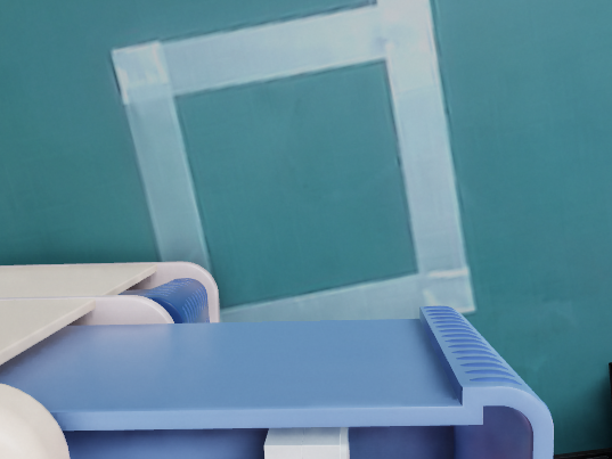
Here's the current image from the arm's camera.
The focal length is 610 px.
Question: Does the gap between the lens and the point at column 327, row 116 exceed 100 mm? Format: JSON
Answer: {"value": true}

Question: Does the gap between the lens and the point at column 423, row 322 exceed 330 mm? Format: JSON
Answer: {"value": false}

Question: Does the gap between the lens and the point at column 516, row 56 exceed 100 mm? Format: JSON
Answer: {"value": true}

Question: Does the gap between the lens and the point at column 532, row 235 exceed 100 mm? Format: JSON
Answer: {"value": true}

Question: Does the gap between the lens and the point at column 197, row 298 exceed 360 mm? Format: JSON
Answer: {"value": false}

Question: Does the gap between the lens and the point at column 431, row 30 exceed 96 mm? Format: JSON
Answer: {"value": true}

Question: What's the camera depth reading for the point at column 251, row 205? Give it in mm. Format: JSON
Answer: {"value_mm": 241}

